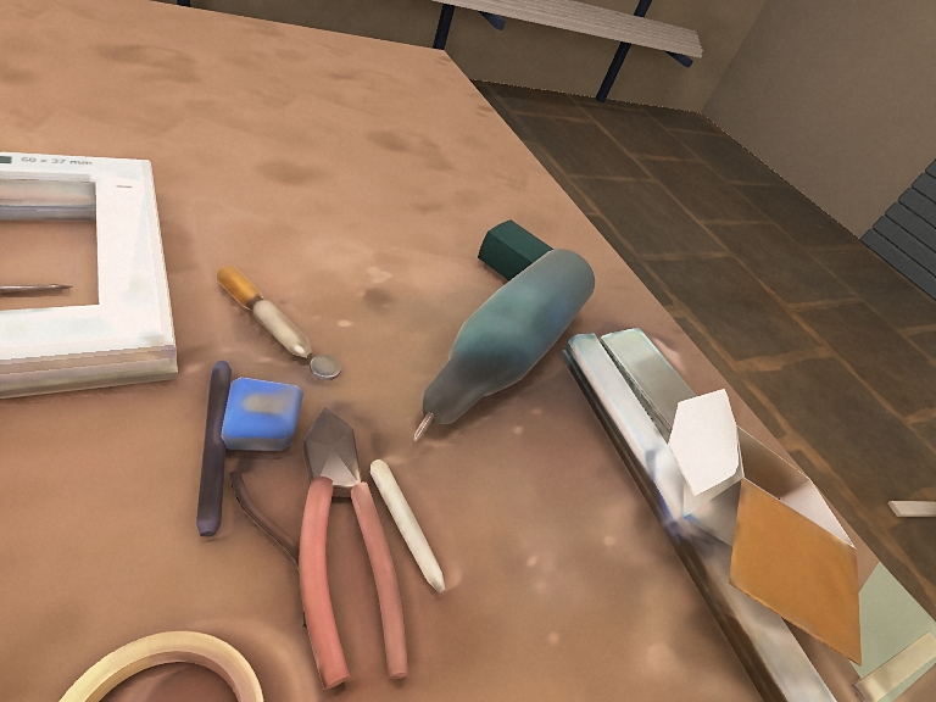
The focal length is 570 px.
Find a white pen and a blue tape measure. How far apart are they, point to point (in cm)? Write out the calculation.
White pen: pixel (432, 574), depth: about 37.0 cm
Blue tape measure: pixel (276, 413), depth: about 40.0 cm
Offset in the image plane: about 15.2 cm
Depth offset = 40.0 - 37.0 = 3.0 cm
Straight-line distance = sqrt(offset in the image plane^2 + depth offset^2) = sqrt(15.2^2 + 3.0^2) = 15.5 cm
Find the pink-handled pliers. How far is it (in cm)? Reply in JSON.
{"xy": [324, 455], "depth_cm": 40.1}
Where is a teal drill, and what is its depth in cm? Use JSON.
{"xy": [503, 322], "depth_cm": 48.3}
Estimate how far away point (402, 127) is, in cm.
82.8
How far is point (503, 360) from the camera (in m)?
0.471
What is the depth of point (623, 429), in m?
0.501
